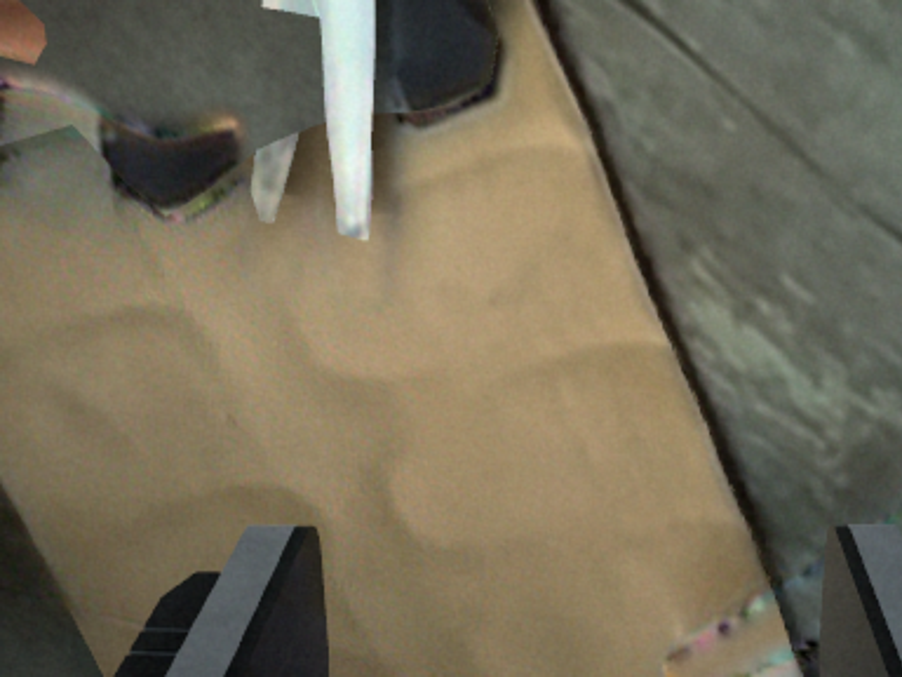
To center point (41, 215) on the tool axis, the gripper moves 10 centimeters left and 1 centimeter up.
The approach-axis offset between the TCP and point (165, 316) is 12 centimeters.
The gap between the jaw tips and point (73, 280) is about 16 centimeters.
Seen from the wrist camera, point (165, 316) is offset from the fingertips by 8 centimeters left.
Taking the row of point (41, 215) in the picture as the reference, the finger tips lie below it.
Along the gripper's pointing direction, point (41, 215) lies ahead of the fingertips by 12 centimeters.
